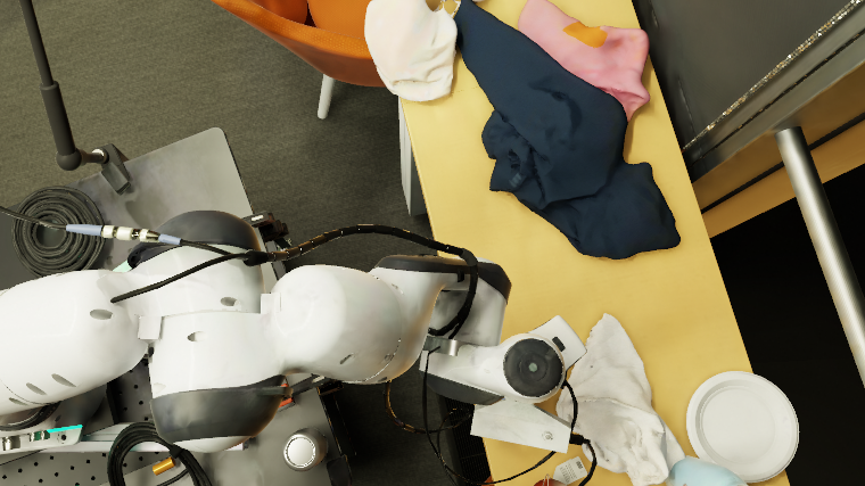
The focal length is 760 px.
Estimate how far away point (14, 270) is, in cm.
121.3
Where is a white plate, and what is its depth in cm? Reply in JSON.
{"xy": [752, 446], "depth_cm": 122.5}
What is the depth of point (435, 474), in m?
1.962
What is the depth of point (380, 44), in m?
1.365
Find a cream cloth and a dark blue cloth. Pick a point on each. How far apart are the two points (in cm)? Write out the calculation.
Cream cloth: at (418, 58), depth ≈ 135.3 cm
Dark blue cloth: at (541, 150), depth ≈ 129.2 cm
Gap in the image plane ≈ 26.6 cm
Depth gap = 135.3 - 129.2 = 6.1 cm
Distance = sqrt(gap in the image plane^2 + depth gap^2) = sqrt(26.6^2 + 6.1^2) = 27.3 cm
